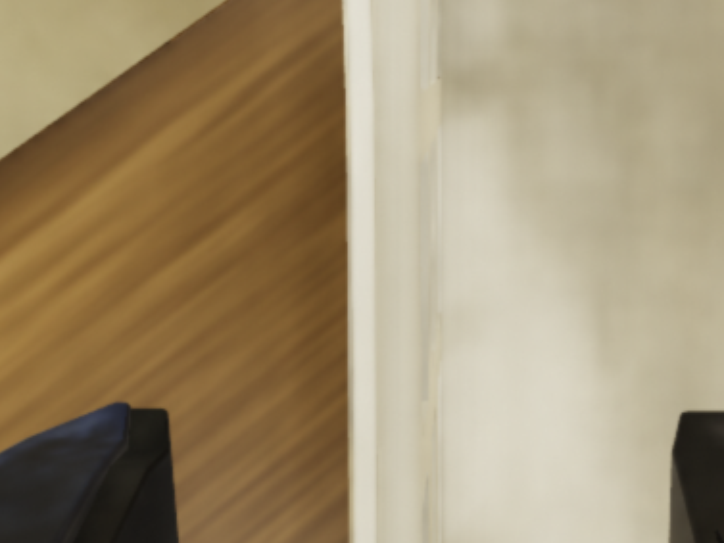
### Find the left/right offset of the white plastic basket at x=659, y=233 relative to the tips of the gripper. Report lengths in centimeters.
About 2.8 centimeters right.

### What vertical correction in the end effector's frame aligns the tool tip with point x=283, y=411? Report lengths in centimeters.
You'd move 1.0 centimeters down.

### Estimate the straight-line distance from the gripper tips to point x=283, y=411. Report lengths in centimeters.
Roughly 5.6 centimeters.

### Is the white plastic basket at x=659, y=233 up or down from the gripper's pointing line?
Move the gripper up.

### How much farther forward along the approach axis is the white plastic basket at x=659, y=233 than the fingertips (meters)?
0.064 meters.

